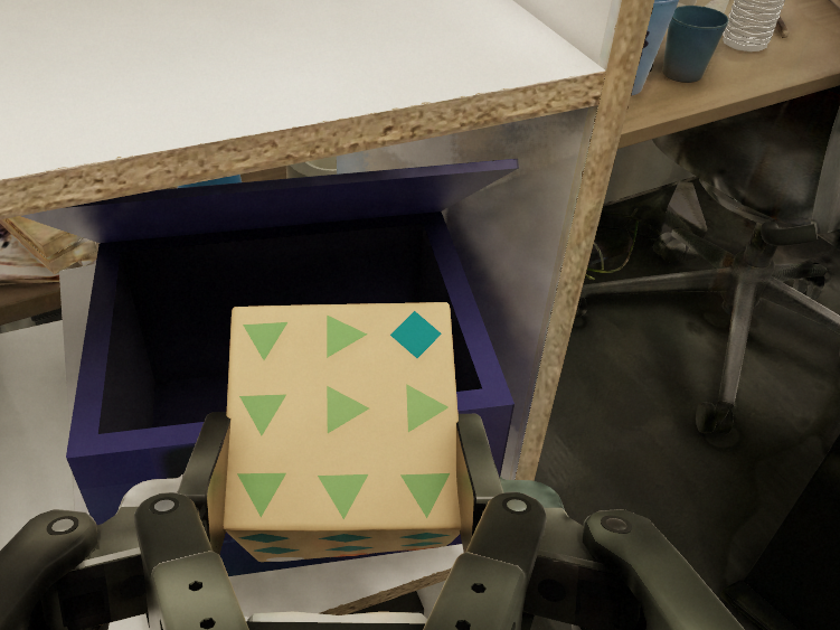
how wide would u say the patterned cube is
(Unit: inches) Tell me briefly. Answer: The patterned cube is roughly 2.2 inches across.
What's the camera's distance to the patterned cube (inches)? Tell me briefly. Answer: From the lens, the patterned cube is about 7.5 inches away.
